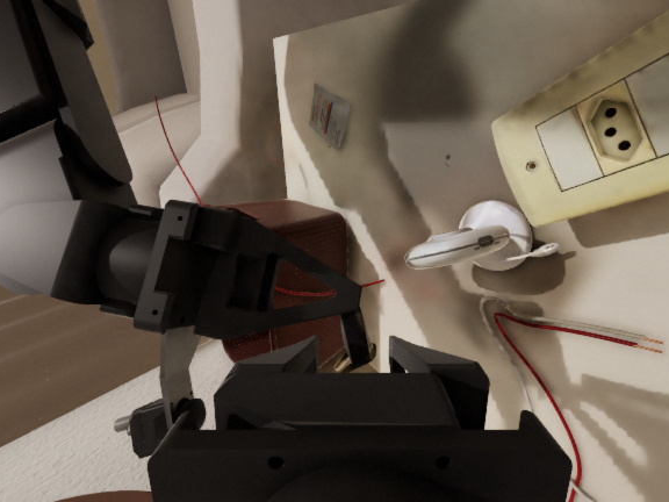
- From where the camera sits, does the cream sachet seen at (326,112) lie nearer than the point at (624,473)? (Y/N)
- N
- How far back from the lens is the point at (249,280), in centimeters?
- about 17.3 centimeters
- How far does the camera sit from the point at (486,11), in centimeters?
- about 22.6 centimeters
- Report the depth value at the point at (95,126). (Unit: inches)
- about 8.7 inches
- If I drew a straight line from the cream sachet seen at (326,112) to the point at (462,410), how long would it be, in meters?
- about 0.388 meters
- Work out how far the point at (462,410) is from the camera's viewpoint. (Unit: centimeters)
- about 10.1 centimeters
